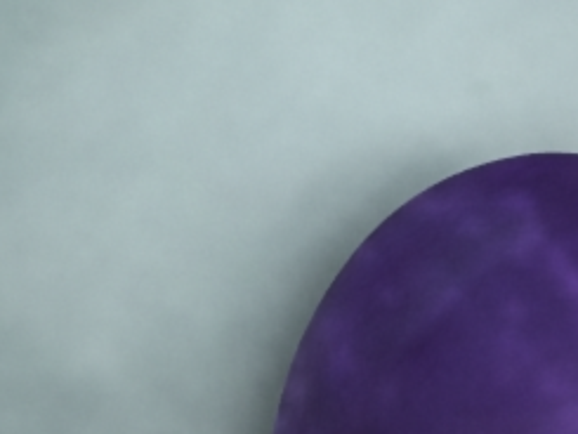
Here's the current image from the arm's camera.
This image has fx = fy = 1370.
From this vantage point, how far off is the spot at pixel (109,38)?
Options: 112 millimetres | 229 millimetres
229 millimetres
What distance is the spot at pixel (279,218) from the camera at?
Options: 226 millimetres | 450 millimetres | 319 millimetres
226 millimetres
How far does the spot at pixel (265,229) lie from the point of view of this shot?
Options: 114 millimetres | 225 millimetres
225 millimetres
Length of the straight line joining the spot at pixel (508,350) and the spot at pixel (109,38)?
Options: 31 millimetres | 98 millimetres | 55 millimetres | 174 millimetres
98 millimetres
